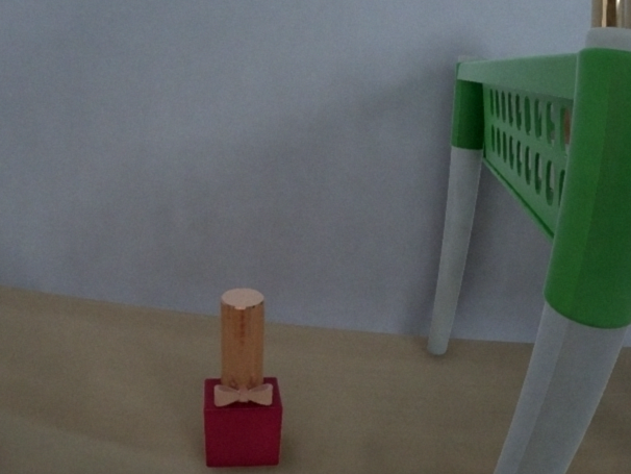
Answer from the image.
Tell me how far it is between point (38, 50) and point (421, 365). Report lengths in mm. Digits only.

304

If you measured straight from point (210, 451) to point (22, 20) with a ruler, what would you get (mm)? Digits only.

281

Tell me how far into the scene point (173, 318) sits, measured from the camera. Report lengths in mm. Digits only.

311

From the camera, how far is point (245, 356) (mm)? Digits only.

178

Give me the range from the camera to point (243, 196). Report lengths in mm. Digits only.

292

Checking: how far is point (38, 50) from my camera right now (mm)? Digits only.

271

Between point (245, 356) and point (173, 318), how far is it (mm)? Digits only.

148

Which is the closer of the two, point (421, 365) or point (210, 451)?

point (210, 451)

